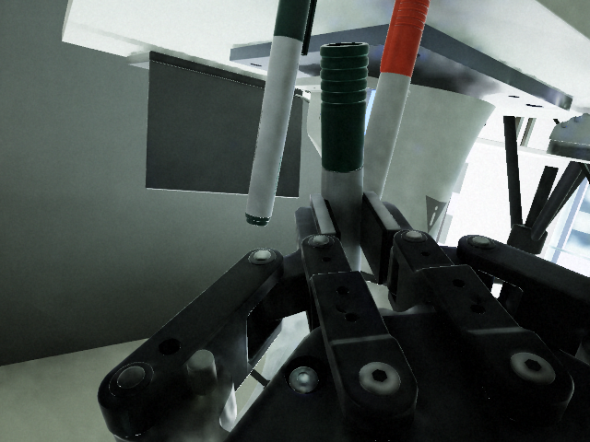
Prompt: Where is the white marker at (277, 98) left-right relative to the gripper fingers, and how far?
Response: 2.3 centimeters left.

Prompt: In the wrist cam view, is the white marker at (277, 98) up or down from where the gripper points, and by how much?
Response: Go 3.6 centimeters up.

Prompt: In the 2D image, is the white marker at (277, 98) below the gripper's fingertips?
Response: No.

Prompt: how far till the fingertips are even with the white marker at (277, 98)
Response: 8.0 centimeters in the pointing direction.

